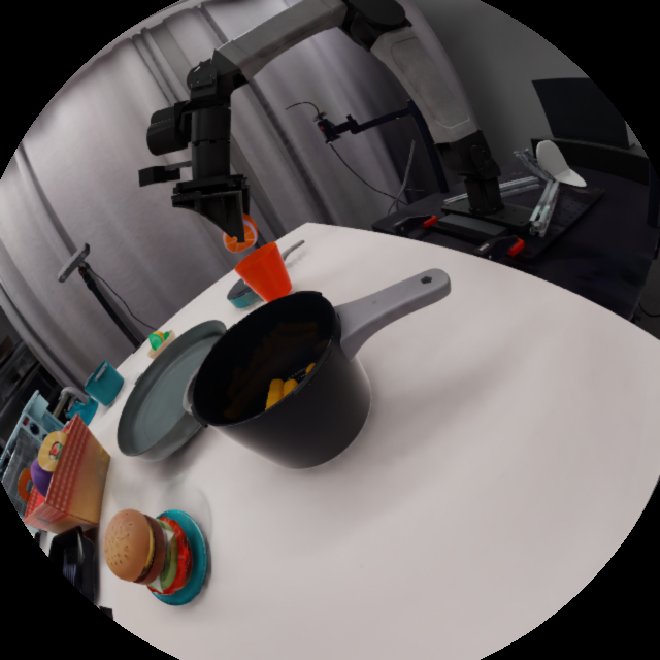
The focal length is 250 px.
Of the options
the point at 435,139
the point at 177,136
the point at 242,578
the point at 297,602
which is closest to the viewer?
the point at 297,602

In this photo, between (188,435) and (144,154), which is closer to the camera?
(188,435)

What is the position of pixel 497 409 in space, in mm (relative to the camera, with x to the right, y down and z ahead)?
(109, 52, 131)

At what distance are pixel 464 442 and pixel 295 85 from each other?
1620mm

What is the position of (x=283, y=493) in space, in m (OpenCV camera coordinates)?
(-0.034, 0.120, 0.154)

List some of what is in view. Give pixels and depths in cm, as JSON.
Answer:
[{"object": "orange cup", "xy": [274, 273], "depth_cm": 36.1}, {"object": "toy burger top bun", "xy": [130, 526], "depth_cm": 9.8}, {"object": "orange slice", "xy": [250, 224], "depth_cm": 32.9}, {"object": "toy tomato slice", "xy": [183, 555], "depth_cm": 11.0}, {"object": "black pot", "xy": [324, 330], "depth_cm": 20.3}, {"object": "checkered basket", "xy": [88, 460], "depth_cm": 22.6}]

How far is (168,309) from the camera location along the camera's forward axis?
1.16 metres

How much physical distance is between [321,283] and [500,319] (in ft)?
0.85

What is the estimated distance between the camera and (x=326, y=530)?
4.80 inches

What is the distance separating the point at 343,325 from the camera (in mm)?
144

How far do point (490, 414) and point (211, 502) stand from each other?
0.761 feet

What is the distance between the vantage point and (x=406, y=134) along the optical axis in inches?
47.00

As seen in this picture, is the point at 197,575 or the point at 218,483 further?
the point at 218,483

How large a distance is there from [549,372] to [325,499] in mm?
178

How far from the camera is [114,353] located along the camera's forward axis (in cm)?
110.0

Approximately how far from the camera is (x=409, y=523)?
0.351 ft

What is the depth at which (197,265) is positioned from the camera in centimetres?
115.4

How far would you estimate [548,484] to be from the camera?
0.266 feet
